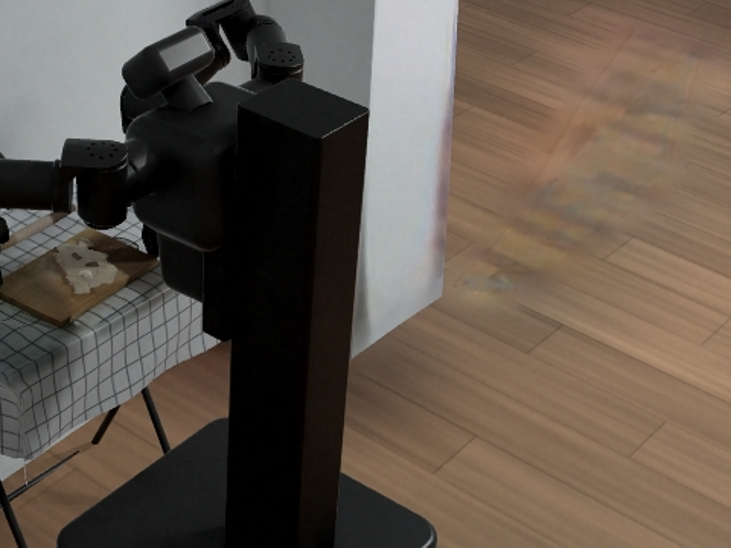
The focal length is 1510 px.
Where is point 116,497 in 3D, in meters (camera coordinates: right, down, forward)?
(-0.526, 0.471, 3.181)

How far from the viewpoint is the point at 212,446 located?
334.0 cm

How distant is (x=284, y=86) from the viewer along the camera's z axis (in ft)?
8.479

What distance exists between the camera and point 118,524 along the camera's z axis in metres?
3.113

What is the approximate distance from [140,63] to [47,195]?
0.296 metres

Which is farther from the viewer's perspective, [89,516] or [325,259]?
[89,516]

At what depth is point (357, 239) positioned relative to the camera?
2662mm

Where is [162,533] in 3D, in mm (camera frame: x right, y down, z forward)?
(-418, 534, 3100)

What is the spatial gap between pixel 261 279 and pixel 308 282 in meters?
0.108

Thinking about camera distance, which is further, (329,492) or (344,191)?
(329,492)

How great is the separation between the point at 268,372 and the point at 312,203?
0.395 meters

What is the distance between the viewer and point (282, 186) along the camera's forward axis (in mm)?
2526

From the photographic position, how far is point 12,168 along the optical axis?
251.2 cm

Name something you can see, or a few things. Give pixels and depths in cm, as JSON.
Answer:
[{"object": "white dough sheet", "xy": [102, 271], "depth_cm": 310.9}, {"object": "wooden board", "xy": [58, 299], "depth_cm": 302.5}]

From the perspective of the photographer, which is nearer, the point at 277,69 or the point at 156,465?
the point at 277,69

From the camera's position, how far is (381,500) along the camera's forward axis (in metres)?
3.235

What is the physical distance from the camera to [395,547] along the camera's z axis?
3117 mm

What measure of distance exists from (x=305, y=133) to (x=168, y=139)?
0.910 feet
